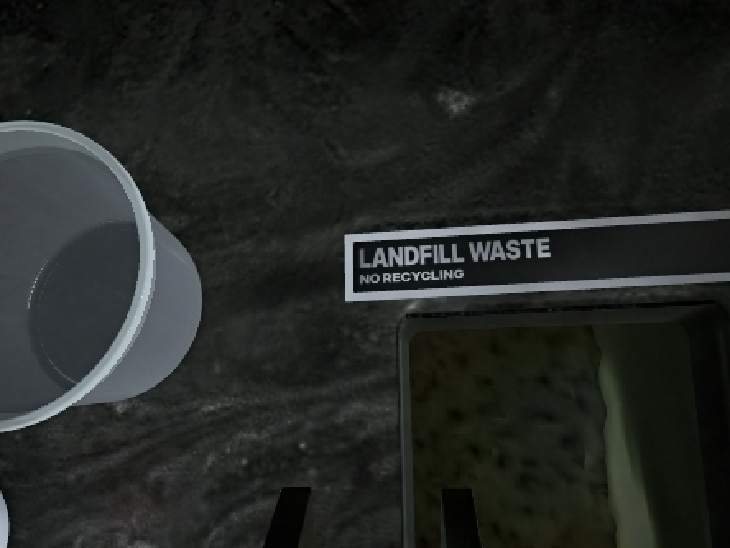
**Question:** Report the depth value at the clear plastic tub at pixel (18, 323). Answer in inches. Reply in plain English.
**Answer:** 12.1in.

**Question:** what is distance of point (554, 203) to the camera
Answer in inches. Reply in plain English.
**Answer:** Point (554, 203) sits about 11.2in away.

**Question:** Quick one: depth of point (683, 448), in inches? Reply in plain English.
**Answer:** Close to 21.4in.

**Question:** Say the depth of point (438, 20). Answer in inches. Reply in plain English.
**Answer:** Estimated at 12.4in.

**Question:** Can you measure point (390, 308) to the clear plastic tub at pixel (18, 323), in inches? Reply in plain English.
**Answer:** Estimated: 7.1in.

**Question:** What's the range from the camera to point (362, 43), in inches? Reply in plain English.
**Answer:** That's 12.6in.

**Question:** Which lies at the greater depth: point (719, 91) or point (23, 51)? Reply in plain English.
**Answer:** Point (23, 51) is the farther one.

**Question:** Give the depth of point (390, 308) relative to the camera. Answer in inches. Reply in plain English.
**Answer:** I'd say 11.2in.

